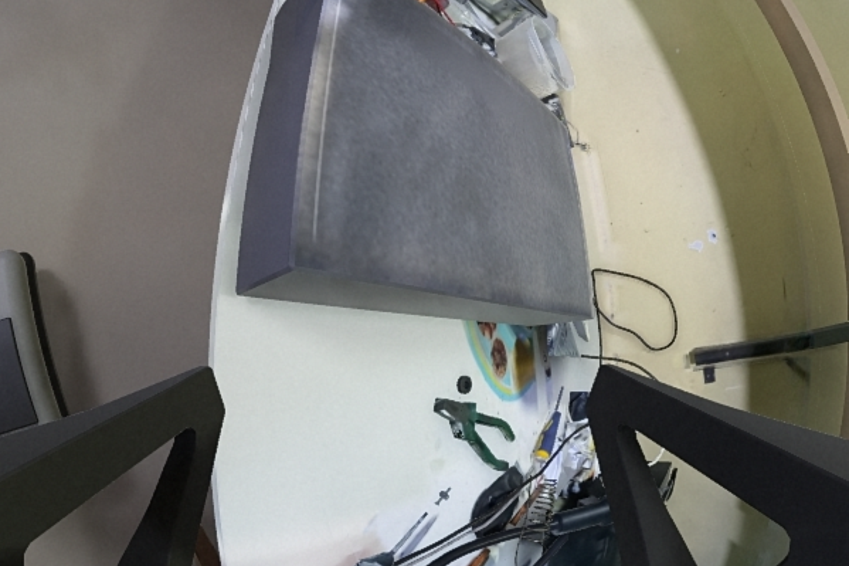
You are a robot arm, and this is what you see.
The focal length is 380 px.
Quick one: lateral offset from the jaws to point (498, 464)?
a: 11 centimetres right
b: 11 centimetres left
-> a
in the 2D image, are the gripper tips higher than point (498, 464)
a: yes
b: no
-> a
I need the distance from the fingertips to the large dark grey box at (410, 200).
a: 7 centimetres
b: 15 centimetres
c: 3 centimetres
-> b
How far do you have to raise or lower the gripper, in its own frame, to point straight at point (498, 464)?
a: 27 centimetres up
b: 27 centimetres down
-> b
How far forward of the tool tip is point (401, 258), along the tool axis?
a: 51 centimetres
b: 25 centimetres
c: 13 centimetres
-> c
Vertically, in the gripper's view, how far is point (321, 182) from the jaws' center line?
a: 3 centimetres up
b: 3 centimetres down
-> a
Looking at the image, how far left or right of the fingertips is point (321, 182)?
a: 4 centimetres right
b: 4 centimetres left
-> b
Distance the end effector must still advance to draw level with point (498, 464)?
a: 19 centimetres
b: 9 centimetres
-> a
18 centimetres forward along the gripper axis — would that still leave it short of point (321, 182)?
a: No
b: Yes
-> a
